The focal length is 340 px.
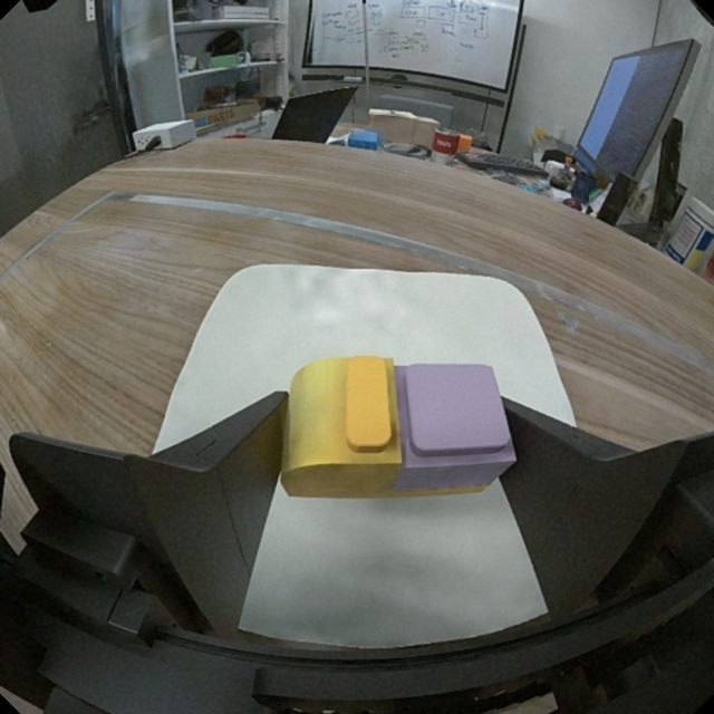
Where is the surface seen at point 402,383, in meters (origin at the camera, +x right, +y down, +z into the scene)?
(0.013, 0.007, 0.095)

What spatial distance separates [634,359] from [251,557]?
11.46 inches

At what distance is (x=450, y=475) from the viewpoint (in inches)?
3.39

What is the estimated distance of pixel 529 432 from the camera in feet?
0.257

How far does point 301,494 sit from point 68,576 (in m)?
0.074

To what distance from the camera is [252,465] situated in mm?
71

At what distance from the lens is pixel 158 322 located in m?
0.212

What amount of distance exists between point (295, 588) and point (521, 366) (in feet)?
0.536

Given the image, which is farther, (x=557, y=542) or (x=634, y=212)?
(x=634, y=212)

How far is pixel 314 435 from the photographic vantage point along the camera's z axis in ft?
0.270

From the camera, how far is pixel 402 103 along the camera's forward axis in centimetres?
145.7

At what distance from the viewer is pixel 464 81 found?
130.0cm

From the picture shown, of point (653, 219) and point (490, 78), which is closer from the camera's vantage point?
point (653, 219)

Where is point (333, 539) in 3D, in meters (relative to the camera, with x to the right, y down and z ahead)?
(-0.010, 0.076, 0.128)

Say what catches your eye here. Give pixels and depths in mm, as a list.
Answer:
- white power outlet box [185, 132]: 513 mm
- dark grey keyboard [500, 160]: 858 mm

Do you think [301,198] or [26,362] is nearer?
[26,362]

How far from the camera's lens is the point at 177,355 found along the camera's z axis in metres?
0.194

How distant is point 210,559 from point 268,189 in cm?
39.1
